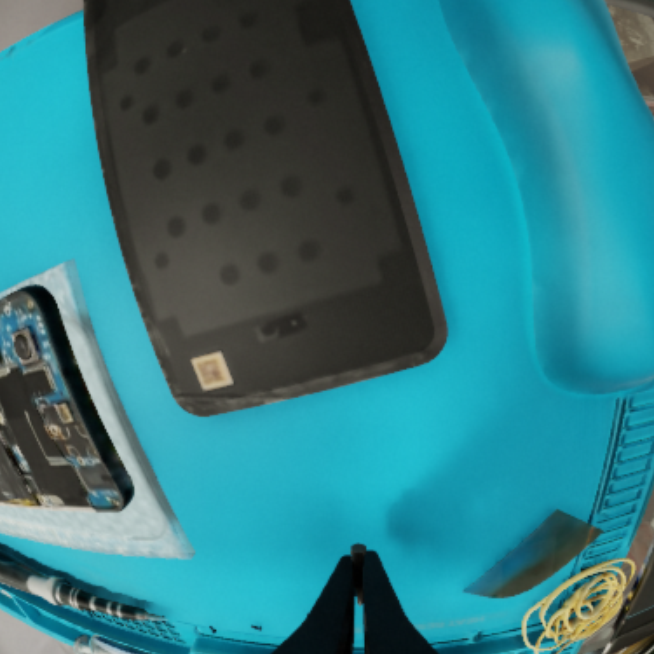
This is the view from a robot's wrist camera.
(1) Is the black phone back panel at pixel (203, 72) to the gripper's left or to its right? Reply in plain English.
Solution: That's left.
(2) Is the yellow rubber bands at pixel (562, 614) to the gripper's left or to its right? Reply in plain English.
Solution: That's right.
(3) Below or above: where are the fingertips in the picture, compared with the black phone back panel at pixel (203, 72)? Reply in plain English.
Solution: In the picture, the fingertips are below the black phone back panel at pixel (203, 72).
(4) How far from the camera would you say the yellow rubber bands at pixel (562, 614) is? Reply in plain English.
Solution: Somewhere near 110 mm.
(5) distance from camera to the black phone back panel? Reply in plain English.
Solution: It's roughly 85 mm from the lens.
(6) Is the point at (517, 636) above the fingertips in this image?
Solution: No.
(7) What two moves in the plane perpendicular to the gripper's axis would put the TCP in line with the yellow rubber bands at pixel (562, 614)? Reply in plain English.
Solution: Move 81 mm right and 59 mm down.
